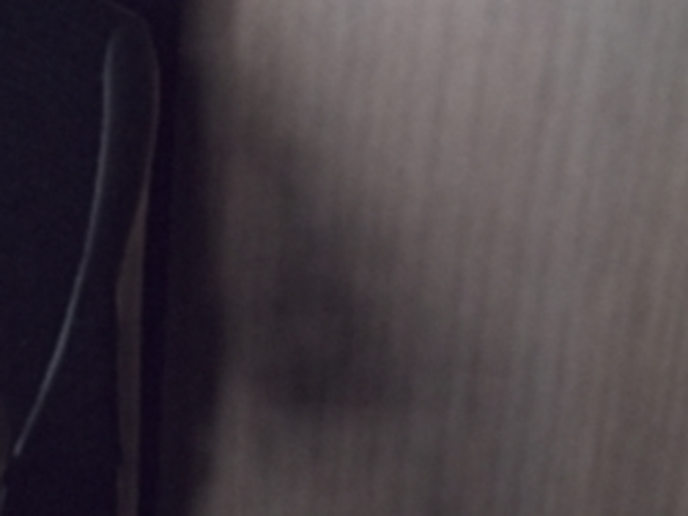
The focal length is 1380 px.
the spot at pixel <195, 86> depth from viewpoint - 14 cm
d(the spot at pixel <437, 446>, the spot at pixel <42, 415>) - 5 cm
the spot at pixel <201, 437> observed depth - 15 cm
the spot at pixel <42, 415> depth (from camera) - 9 cm
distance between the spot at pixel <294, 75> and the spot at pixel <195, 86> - 1 cm
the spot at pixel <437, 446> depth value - 14 cm
